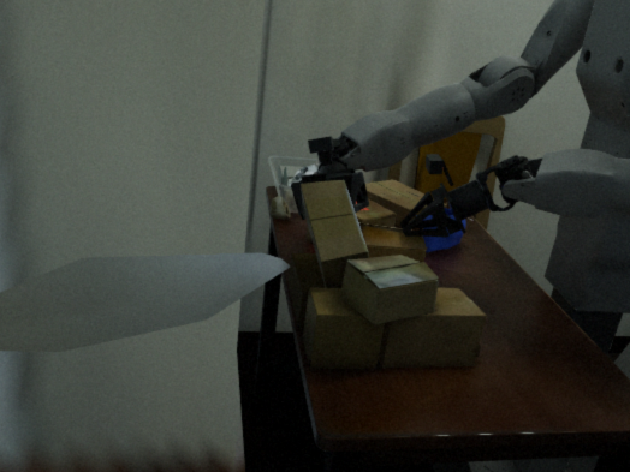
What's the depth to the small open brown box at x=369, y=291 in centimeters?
~90.1 centimeters
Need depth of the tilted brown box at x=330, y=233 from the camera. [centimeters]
~98.6 centimeters
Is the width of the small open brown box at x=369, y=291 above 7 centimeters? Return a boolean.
true
